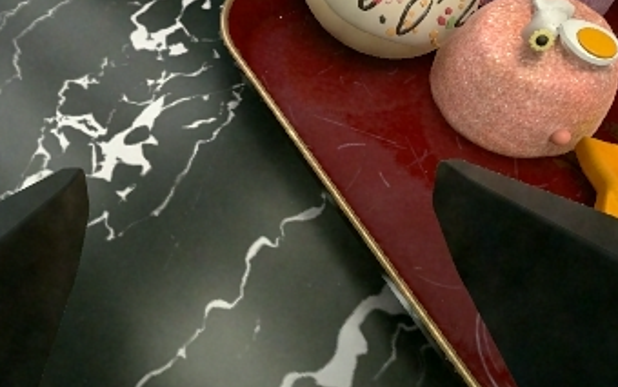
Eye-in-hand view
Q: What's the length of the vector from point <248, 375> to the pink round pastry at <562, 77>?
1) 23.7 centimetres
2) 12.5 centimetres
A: 2) 12.5 centimetres
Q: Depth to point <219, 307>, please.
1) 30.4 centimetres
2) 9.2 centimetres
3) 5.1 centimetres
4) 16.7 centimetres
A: 4) 16.7 centimetres
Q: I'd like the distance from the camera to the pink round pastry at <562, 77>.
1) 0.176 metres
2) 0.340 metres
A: 1) 0.176 metres
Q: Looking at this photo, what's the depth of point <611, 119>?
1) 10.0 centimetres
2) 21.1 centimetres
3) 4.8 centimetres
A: 2) 21.1 centimetres
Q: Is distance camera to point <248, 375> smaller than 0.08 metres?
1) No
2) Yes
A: 1) No
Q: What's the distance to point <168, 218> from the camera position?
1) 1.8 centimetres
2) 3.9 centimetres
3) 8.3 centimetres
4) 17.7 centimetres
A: 4) 17.7 centimetres
